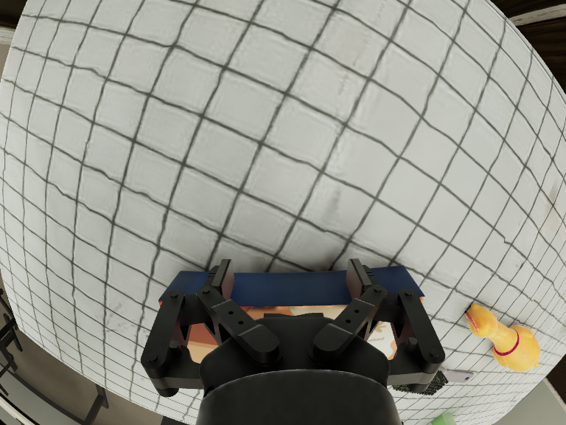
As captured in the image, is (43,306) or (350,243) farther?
(43,306)

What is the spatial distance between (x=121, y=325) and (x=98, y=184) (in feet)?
0.550

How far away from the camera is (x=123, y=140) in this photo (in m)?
0.174

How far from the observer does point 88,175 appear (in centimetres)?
18.1

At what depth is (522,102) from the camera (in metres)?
0.158

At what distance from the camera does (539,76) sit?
14.5cm

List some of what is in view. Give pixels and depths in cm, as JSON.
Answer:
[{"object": "yellow rubber chicken", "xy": [519, 347], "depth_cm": 22.1}]

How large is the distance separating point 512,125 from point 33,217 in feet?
1.676

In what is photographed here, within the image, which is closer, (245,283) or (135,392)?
(245,283)

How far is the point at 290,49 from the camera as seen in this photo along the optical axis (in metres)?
0.154

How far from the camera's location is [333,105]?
16.9 cm

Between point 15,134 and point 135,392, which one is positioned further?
point 135,392

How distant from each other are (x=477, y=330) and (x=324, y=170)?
24.7cm

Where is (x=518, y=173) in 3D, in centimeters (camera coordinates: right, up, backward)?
(23.9, 3.9, -18.2)

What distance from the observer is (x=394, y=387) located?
0.778 ft

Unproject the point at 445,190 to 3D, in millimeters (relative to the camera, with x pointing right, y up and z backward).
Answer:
(138, 19, -189)

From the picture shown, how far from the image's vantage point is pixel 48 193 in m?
0.185

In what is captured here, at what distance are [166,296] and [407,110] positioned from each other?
207mm
